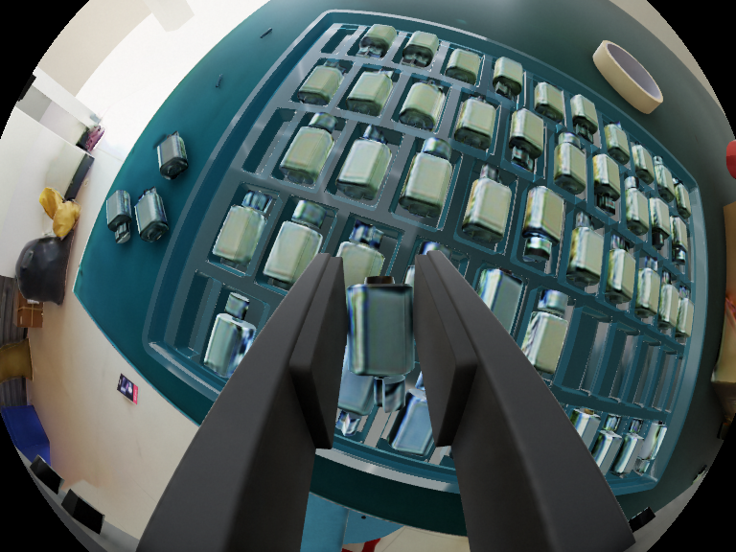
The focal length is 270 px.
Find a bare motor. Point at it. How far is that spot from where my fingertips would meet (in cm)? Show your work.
Where the fingertips would meet: at (379, 292), depth ≈ 7.4 cm
Bare motor: at (371, 345), depth ≈ 7.1 cm
Ahead = object depth − fingertip depth = 7.1 − 7.4 = -0.3 cm
Right of the fingertips ≈ -0.2 cm
Down from the fingertips ≈ 1.4 cm
Distance = √(ahead² + right² + down²) = √((-0.3)² + (-0.2)² + 1.4²) = 1.4 cm
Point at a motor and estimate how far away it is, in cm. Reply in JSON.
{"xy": [546, 333], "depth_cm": 9.8}
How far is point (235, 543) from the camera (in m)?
0.012
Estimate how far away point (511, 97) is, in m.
0.127
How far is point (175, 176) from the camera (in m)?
0.139
